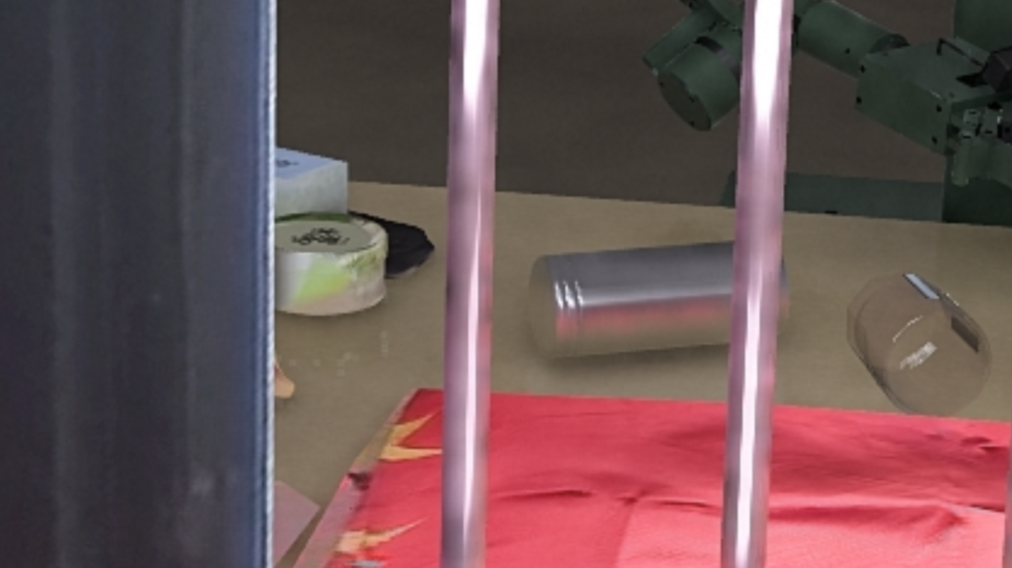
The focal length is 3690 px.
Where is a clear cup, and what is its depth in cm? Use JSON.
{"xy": [928, 379], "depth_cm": 226.0}
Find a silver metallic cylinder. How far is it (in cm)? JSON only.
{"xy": [586, 304], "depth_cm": 224.8}
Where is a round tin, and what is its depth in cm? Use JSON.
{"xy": [362, 290], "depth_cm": 233.5}
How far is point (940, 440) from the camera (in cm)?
213.3
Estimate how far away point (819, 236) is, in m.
2.529
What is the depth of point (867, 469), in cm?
206.3
